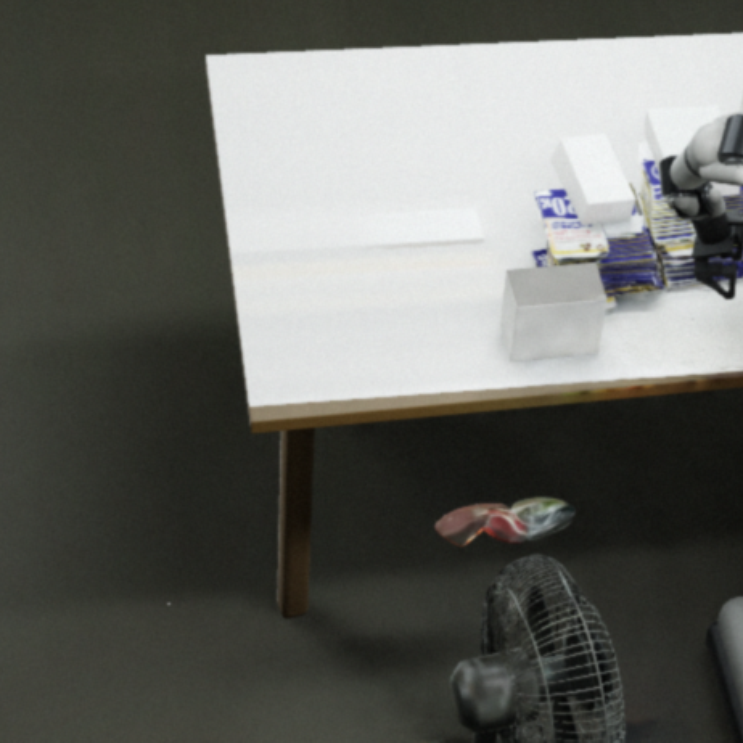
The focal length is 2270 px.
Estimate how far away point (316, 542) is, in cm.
435.7
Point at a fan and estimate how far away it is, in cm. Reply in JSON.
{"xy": [579, 674], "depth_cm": 362.4}
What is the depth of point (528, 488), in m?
4.503
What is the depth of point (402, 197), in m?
3.953
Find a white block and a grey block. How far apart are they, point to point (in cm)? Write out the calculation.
White block: pixel (610, 198), depth ≈ 377.0 cm
Grey block: pixel (558, 320), depth ≈ 364.5 cm
Offset in the image plane ≈ 21.9 cm
Depth offset = 377.0 - 364.5 = 12.5 cm
Straight-line distance = √(offset in the image plane² + depth offset²) = √(21.9² + 12.5²) = 25.2 cm
